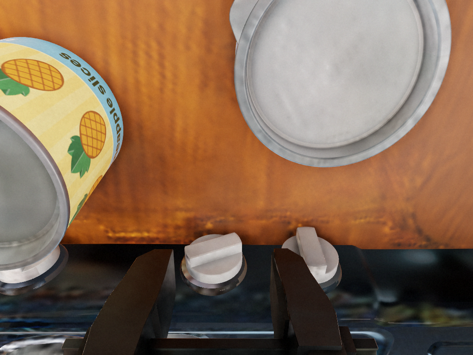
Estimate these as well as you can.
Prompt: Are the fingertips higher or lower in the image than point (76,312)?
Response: In the image, the fingertips appear higher than point (76,312).

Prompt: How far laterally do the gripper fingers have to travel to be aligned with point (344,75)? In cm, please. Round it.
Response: Right 4 centimetres.

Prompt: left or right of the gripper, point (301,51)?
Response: Right.

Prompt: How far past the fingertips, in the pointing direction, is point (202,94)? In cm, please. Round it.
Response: Roughly 3 centimetres.

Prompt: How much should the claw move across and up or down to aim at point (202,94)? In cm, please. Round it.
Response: Left 1 centimetre and up 7 centimetres.

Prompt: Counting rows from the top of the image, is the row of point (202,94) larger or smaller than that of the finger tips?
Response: The row number is smaller for point (202,94).

